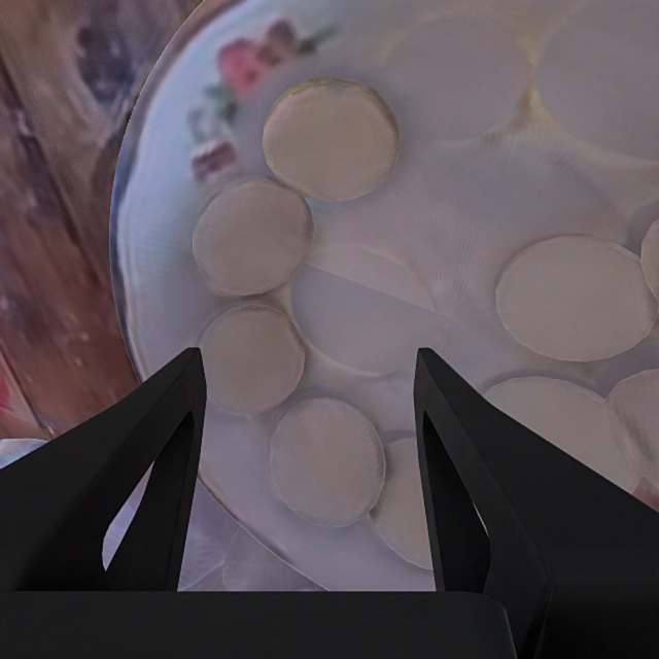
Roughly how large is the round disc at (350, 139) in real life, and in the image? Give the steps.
Actual size ≈ 3.8 cm
Endpoints: (262, 139), (399, 139)
Apparent size = 399 − 262 = 137 px
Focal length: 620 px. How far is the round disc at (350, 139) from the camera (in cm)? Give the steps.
Distance from the camera = focal length × actual size ÷ apparent size = 620 × 3.8 ÷ 137 = 17.2 cm
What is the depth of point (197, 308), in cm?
21.5
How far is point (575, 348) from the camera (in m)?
0.183
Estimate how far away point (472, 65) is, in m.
0.154
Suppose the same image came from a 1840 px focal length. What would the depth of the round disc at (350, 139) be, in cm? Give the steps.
Distance from the camera = focal length × actual size ÷ apparent size = 1840 × 3.8 ÷ 137 = 51.0 cm
